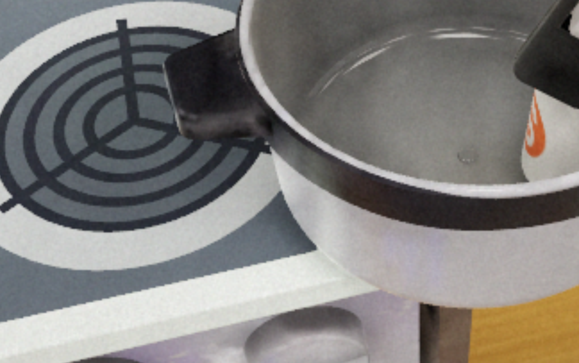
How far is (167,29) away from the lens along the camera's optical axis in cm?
35.6

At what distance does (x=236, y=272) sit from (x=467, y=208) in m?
0.088

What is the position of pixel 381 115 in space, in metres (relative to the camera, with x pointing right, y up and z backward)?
(0.030, 0.021, -0.315)

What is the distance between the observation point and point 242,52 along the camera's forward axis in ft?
0.836

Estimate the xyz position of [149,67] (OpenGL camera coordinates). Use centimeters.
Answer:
(-4.8, 3.9, -34.5)

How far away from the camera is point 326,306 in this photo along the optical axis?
0.319 meters

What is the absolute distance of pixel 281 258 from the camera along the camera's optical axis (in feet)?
0.941

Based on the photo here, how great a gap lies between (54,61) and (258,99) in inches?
5.19

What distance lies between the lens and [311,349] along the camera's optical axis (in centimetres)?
31.3

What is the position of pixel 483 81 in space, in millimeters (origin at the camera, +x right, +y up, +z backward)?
(64, 33, -320)

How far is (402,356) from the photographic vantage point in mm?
355

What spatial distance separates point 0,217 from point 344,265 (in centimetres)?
11.1

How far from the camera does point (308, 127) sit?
1.032 ft

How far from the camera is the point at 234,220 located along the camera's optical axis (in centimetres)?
29.8

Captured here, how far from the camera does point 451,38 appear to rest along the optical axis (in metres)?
0.333
